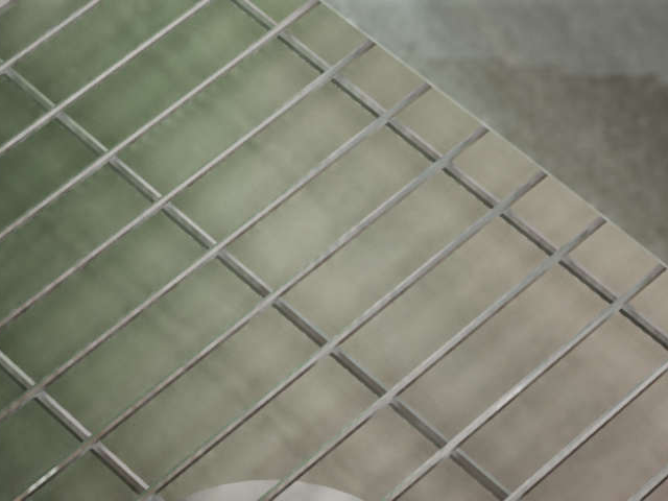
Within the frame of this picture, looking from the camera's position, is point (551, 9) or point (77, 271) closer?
point (551, 9)

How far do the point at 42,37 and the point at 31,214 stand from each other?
67 millimetres

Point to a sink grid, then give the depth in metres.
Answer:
(392, 123), 0.887 metres

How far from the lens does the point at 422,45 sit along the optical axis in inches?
33.88

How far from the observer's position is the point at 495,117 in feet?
2.812

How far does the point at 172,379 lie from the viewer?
0.830 metres

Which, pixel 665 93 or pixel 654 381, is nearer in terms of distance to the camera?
pixel 665 93

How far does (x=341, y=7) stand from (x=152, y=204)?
84 millimetres

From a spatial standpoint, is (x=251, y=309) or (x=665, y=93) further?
(x=251, y=309)

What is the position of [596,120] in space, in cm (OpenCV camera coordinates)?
(7.1, -3.5, 80.6)

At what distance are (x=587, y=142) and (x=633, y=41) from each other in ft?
0.226

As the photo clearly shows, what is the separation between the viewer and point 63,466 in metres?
0.813

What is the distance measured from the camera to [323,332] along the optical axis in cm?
84.3

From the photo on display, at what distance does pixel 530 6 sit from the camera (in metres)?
0.786

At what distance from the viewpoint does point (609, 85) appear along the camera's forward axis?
784mm

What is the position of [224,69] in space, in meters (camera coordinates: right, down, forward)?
(-0.033, -0.055, 0.895)

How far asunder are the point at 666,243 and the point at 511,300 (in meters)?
0.049

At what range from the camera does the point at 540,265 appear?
854mm
